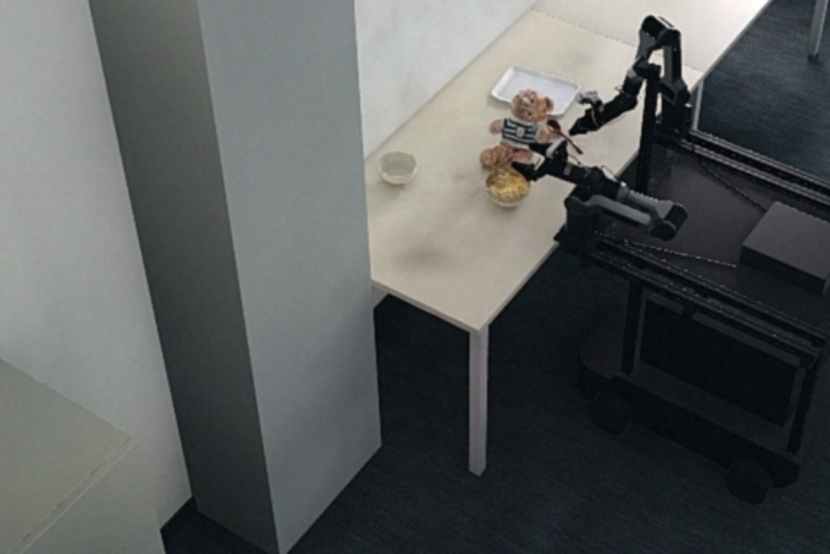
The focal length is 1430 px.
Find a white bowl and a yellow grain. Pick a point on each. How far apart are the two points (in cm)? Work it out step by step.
White bowl: at (388, 166), depth ≈ 447.4 cm
Yellow grain: at (513, 183), depth ≈ 437.4 cm
Gap in the image plane ≈ 39.1 cm
Depth gap = 447.4 - 437.4 = 10.0 cm
Straight-line distance = √(gap in the image plane² + depth gap²) = √(39.1² + 10.0²) = 40.4 cm
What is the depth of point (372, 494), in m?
4.491
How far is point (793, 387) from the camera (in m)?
4.253
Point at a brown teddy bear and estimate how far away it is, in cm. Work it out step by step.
Pixel: (516, 130)
Opposite edges: (488, 170), (549, 98)
Size in pixels = √((549 - 488)² + (170 - 98)²) = 94 px
True size ≈ 29.5 cm
Distance from the camera = focal length · true size / size in pixels = 1430 · 29.5 / 94 = 448.8 cm
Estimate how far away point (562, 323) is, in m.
5.028
